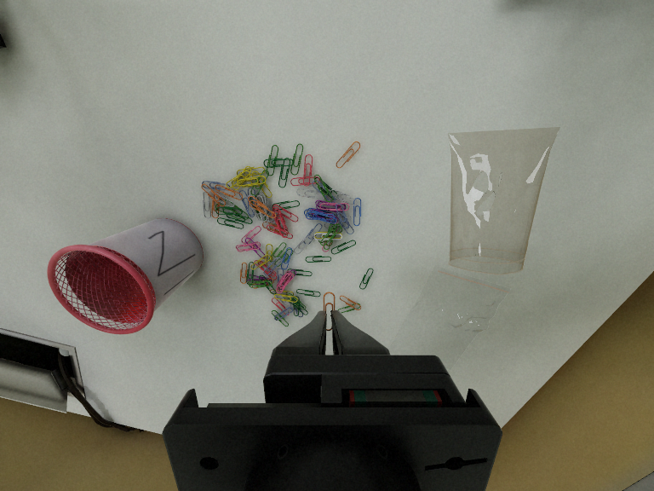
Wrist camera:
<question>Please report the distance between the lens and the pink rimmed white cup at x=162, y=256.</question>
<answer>Somewhere near 24.2 cm.</answer>
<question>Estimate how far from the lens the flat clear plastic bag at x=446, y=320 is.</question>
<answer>31.0 cm.</answer>
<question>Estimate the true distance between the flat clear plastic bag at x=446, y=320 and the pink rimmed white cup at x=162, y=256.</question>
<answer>roughly 32.9 cm</answer>
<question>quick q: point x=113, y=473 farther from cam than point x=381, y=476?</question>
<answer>yep</answer>
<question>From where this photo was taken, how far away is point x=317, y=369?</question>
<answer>About 8.9 cm.</answer>
